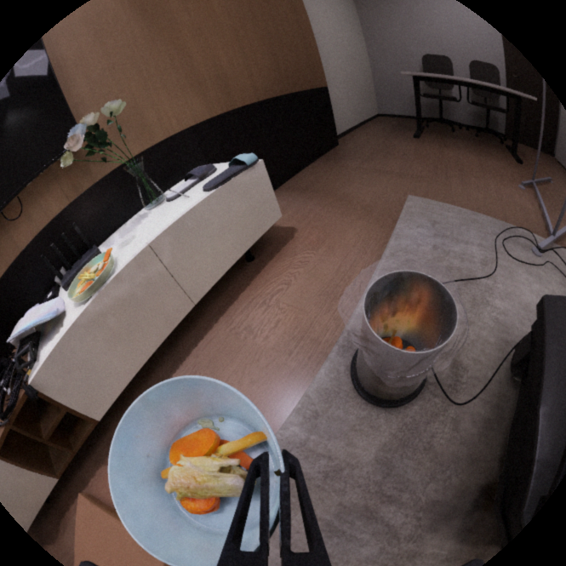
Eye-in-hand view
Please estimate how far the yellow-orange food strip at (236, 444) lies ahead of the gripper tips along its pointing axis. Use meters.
Approx. 0.025 m.
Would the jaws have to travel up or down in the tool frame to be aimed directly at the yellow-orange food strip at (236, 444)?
Down.
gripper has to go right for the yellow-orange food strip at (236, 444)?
No.
